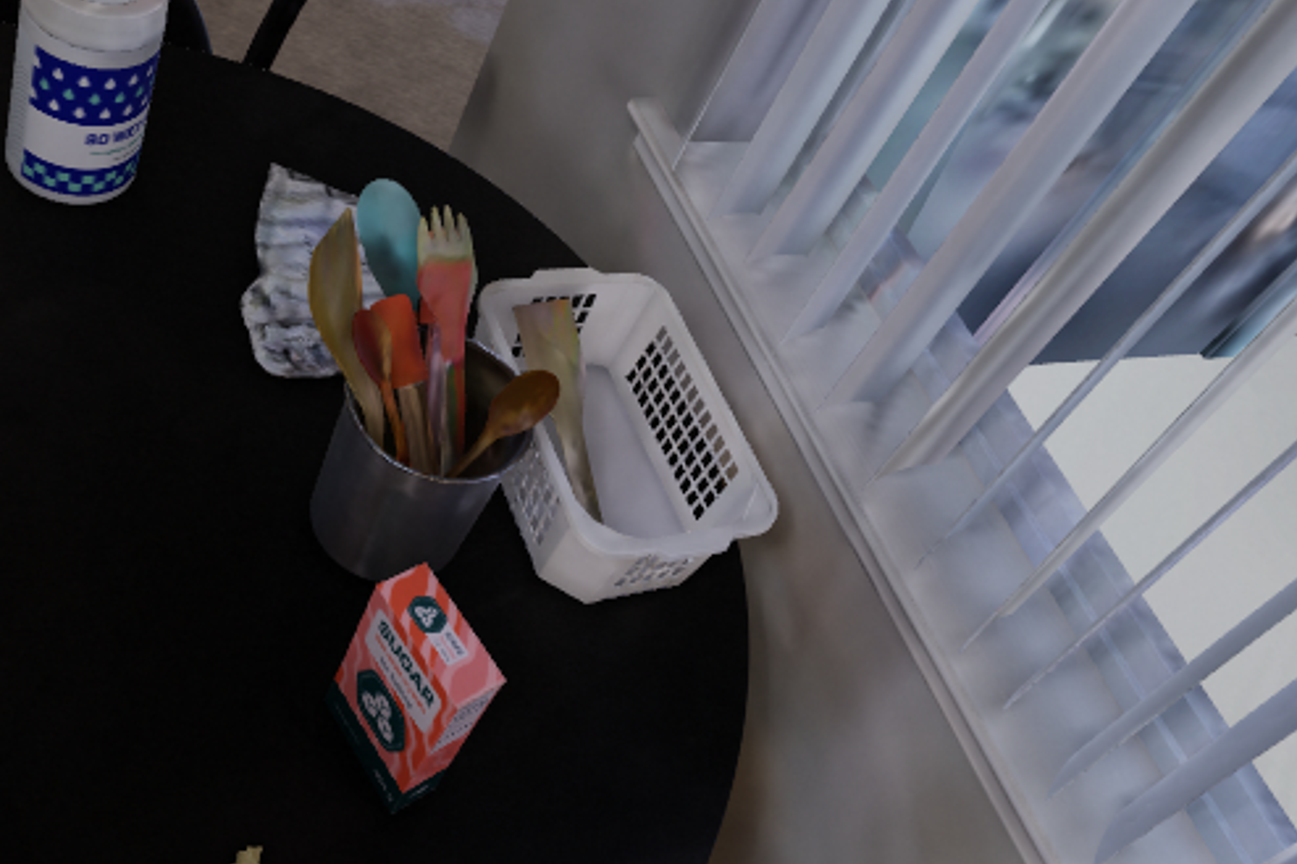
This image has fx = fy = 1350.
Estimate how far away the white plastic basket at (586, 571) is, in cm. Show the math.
Real size ≈ 29.8 cm
Edges: (550, 271), (676, 585)
Apparent size = √((676 - 550)² + (585 - 271)²) = 338 px
Depth = focal length · real size / apparent size = 1350 · 29.8 / 338 = 119.0 cm
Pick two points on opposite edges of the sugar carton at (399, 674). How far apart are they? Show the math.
Real size ≈ 11.7 cm
Edges: (362, 618), (454, 756)
Apparent size = √((454 - 362)² + (756 - 618)²) = 166 px
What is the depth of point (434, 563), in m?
1.07
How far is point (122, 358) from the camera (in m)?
1.10
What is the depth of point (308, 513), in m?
1.08
